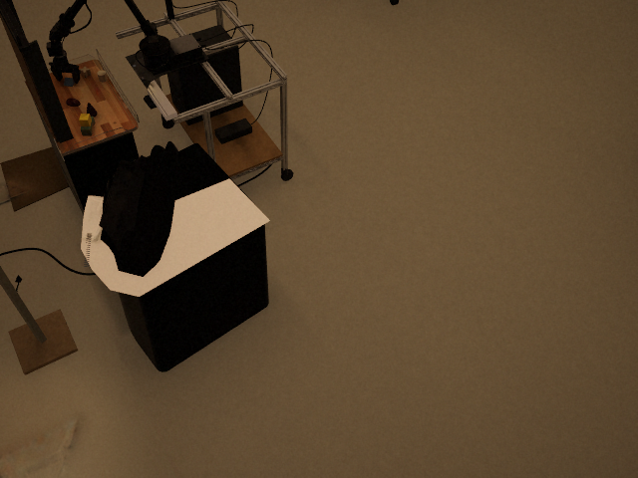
Width across the black jacket near column 131, row 219, please. Say it as you would aloud. Twenty-two centimetres
Estimate depth: the black box near column 212, row 225. Say it as you would aloud. One hundred ninety-five centimetres
i need the depth for the black jacket near column 131, row 219
Say it as you would aloud. One hundred ninety-one centimetres
From the black box near column 212, row 225, how far is the black jacket near column 131, row 219? Say it as you would aloud. Twenty-four centimetres
